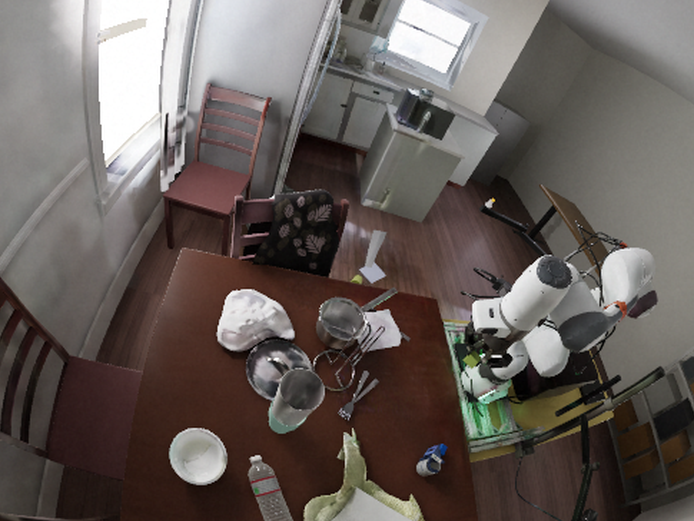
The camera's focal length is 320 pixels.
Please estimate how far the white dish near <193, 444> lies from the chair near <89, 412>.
It's about 54.8 cm.
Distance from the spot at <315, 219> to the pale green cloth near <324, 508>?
90.5 cm
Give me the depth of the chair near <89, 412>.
Roughly 77.2 cm from the viewpoint.
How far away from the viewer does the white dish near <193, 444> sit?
Approximately 62.4 cm.
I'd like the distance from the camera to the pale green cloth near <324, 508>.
I'd say 62.5 cm.
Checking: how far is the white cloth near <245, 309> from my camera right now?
It's roughly 91.7 cm from the lens.
